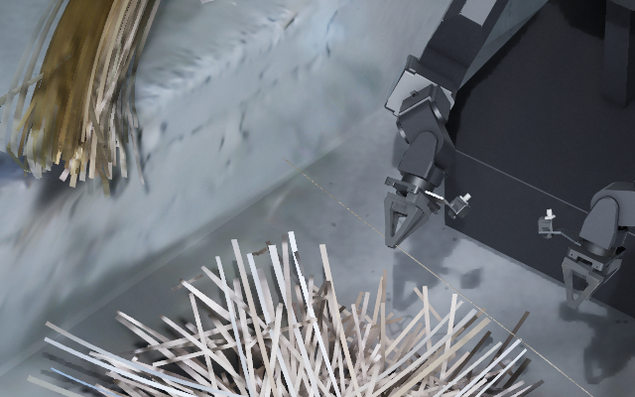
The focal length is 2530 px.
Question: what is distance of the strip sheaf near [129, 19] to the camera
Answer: I'd estimate 4.65 meters.

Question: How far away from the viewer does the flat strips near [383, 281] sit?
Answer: Maybe 4.57 meters.

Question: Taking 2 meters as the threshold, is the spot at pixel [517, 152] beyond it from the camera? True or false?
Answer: true

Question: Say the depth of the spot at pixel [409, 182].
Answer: It's roughly 4.19 meters from the lens.

